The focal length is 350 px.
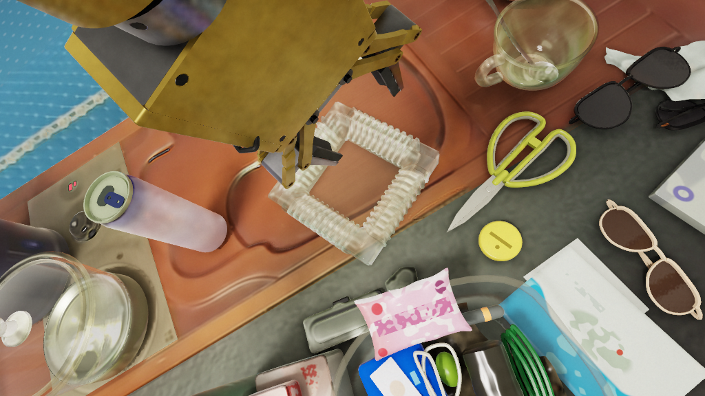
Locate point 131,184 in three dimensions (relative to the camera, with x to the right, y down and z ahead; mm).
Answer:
(-221, -13, 348)

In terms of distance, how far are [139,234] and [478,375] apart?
37.0cm

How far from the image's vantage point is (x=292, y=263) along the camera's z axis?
465 mm

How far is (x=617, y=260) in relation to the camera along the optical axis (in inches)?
14.94

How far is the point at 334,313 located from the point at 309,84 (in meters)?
0.326

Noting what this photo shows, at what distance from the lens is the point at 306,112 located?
180mm

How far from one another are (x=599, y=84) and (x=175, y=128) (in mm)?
513

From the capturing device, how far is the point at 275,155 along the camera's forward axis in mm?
253

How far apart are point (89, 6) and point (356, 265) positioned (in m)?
0.398

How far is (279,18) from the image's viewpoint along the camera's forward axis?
11.6 centimetres

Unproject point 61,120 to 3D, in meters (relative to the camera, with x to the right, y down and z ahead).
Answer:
(-0.740, -0.197, 0.884)

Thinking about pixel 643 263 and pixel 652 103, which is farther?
pixel 652 103

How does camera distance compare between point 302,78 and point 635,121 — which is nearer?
point 302,78

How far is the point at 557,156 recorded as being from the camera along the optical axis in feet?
1.406

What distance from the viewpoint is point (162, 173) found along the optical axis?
0.566m

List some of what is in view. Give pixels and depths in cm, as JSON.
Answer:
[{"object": "white flat packet", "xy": [580, 247], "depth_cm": 39.0}, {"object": "green cord", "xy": [520, 349], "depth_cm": 33.2}, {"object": "drink can", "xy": [132, 205], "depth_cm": 34.5}, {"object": "white cable", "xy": [429, 386], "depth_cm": 31.5}, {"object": "yellow round disc", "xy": [506, 240], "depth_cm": 40.1}, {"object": "pink framed sunglasses", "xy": [624, 236], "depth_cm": 37.1}]

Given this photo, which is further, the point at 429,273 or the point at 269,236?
the point at 269,236

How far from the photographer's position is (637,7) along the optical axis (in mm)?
464
